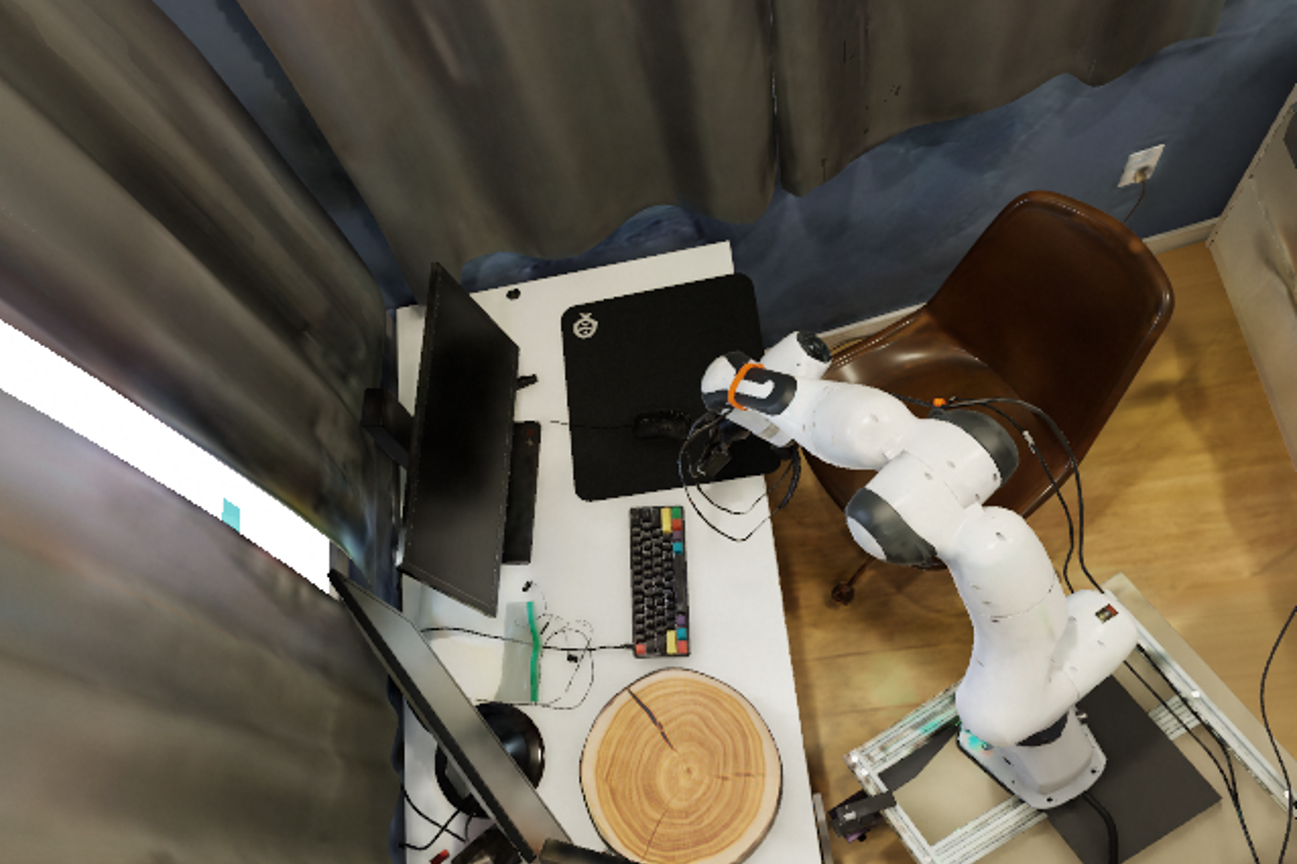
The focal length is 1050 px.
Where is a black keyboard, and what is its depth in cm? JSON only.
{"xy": [661, 610], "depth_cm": 194.0}
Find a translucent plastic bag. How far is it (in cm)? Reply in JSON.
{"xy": [517, 645], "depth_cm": 201.9}
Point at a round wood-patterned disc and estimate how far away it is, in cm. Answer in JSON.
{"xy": [682, 738], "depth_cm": 181.4}
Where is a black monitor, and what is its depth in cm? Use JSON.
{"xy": [470, 749], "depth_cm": 160.6}
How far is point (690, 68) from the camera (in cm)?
167.9
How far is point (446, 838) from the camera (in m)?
1.95
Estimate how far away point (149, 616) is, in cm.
122.4
